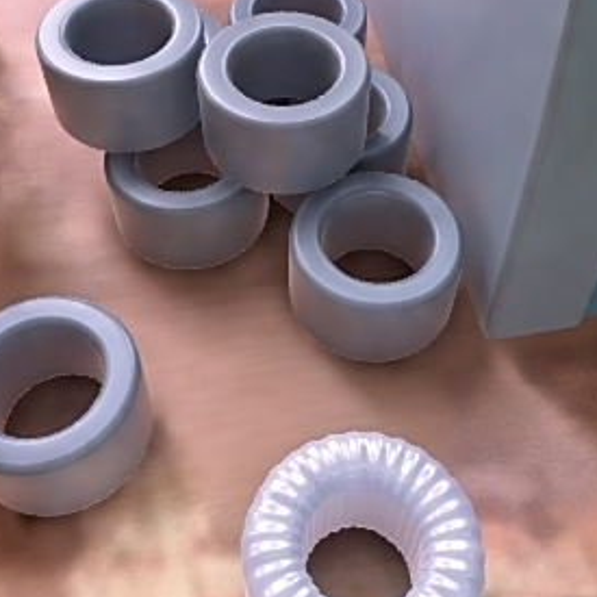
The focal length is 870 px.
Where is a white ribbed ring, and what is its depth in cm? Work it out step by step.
Position in the image: (446, 556)
Opposite edges: (240, 569), (483, 569)
Size in the image = 483 - 240 = 243 px
Actual size ≈ 6.3 cm
Distance = focal length × actual size / size in the image = 870 × 6.3 / 243 = 22.6 cm
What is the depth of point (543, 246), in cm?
27.6
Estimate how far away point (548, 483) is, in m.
0.28
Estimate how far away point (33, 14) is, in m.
0.43
